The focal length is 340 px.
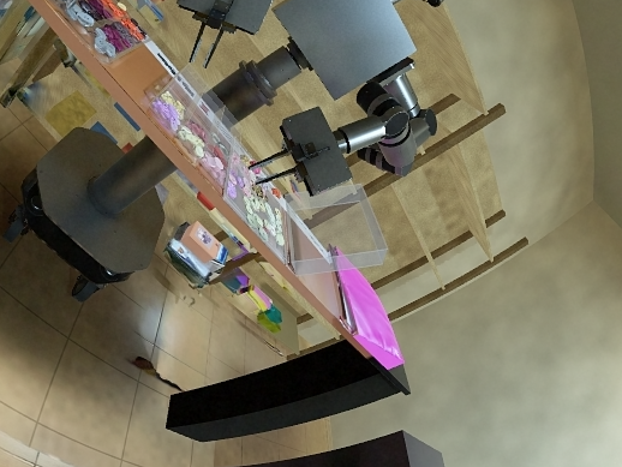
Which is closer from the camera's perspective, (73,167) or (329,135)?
(329,135)

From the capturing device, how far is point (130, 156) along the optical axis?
1.006 m

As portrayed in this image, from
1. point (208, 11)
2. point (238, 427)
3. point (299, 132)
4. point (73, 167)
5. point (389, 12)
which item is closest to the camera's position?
point (208, 11)

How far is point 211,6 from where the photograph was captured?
0.448 m

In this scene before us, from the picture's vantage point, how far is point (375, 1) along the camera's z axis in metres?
0.783

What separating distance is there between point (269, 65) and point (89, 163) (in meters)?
0.798

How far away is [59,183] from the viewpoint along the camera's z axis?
930mm

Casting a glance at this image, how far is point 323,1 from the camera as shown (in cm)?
76.9

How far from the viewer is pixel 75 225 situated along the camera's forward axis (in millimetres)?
936

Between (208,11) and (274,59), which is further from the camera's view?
(274,59)

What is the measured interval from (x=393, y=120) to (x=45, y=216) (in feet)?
3.722

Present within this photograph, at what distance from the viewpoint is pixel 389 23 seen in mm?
826

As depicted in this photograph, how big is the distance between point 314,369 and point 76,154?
47.08 inches

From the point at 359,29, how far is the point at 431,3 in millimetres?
254

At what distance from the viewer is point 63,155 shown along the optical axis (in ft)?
3.234

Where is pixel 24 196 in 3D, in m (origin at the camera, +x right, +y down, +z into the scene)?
(-0.967, -0.102, 0.878)

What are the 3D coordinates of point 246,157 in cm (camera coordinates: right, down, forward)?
(-13.3, -15.8, 69.7)
